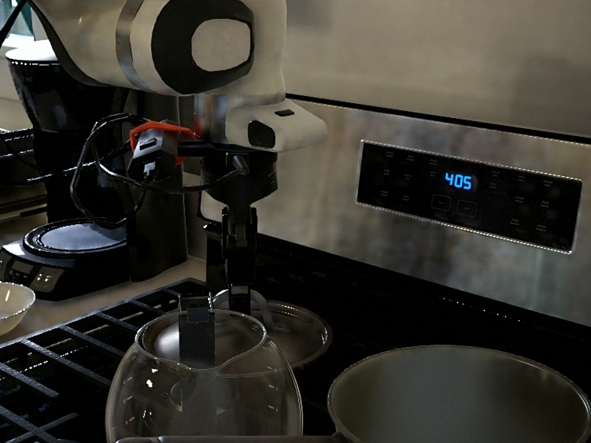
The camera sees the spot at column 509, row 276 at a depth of 92.2 cm.
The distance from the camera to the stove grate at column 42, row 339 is 105.8 cm.
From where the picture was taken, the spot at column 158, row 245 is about 133.0 cm away.
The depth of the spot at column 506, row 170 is 91.9 cm.
